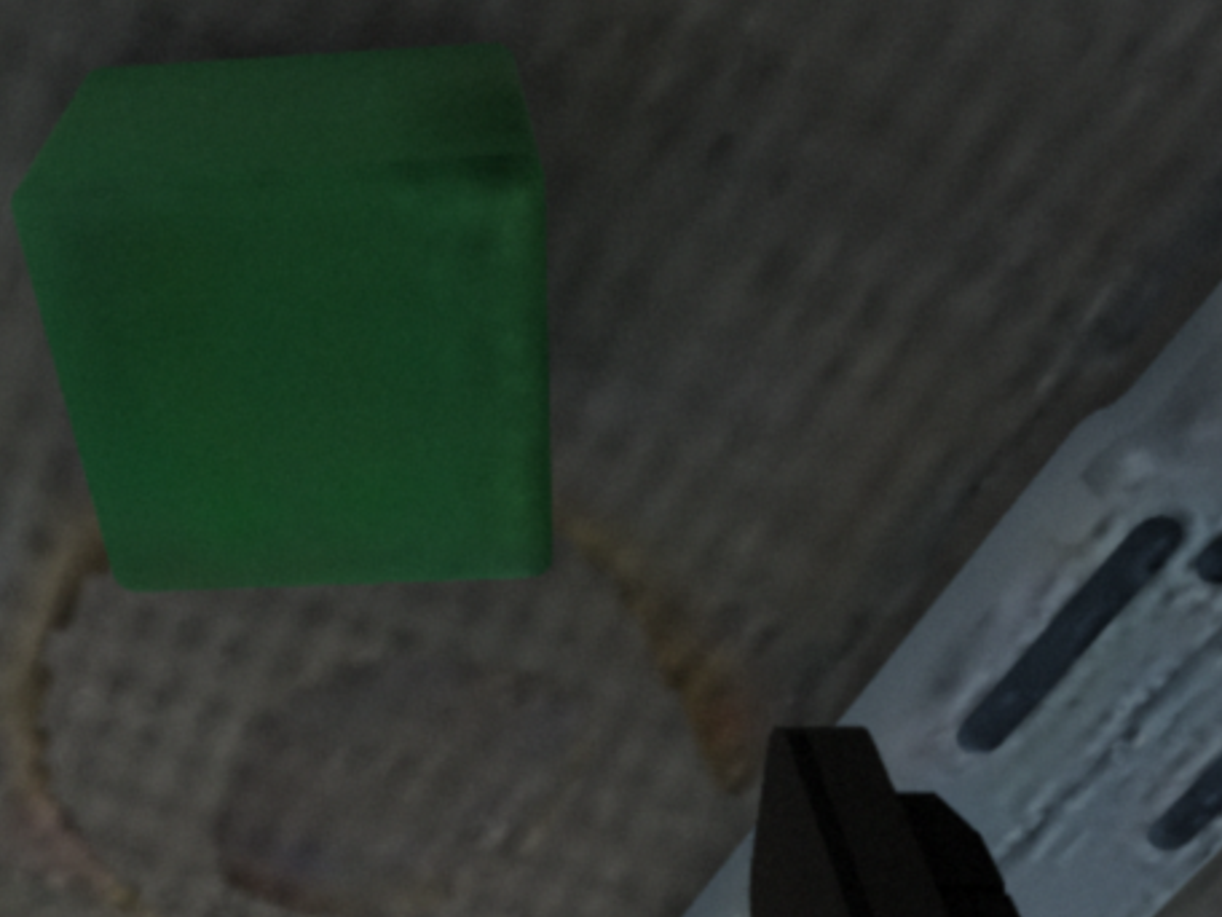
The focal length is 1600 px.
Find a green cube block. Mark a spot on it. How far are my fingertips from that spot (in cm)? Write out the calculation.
Where the fingertips would meet: at (300, 790), depth ≈ 13.5 cm
Green cube block: at (389, 317), depth ≈ 17.6 cm
Forward = object depth - fingertip depth = 17.6 - 13.5 = 4.1 cm
Right of the fingertips ≈ 0.7 cm
Down from the fingertips ≈ -4.5 cm
Straight-line distance = sqrt(forward^2 + right^2 + down^2) = sqrt(4.1^2 + 0.7^2 + (-4.5)^2) = 6.1 cm
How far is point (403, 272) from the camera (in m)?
0.173
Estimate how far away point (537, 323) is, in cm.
17.6
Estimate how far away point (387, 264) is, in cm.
17.3
